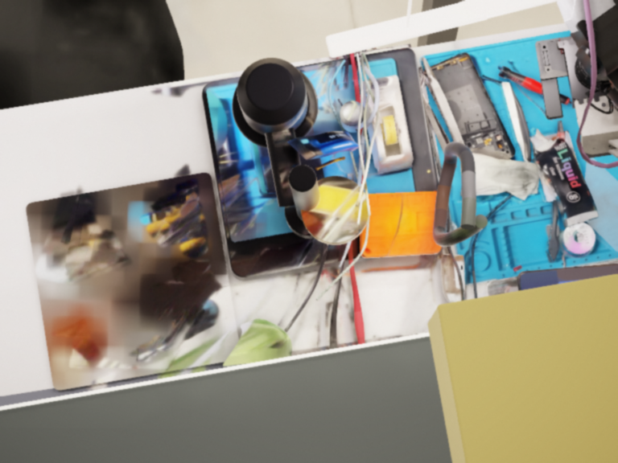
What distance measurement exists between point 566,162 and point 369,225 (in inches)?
11.26

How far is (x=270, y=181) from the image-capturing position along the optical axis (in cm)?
249.4

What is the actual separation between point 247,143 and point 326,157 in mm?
111

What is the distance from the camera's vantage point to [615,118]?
2.272 meters

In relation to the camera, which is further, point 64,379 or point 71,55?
point 71,55

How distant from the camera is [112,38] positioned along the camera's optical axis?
294.1 centimetres

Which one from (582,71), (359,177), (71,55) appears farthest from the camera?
(71,55)

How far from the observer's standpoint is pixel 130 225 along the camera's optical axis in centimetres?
252.6

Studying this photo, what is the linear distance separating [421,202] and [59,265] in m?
0.510

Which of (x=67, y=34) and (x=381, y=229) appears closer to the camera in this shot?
(x=381, y=229)

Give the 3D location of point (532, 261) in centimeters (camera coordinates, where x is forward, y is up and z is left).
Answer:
(250.5, -4.2, -30.9)

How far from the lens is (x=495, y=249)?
8.230 feet

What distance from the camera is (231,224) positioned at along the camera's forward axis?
249.7 centimetres

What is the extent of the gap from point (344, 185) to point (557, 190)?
34.5 cm

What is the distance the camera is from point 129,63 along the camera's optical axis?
2.936 m

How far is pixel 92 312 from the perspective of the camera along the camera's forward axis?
98.99 inches

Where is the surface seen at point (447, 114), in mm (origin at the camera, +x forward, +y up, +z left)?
(2515, 163, -193)
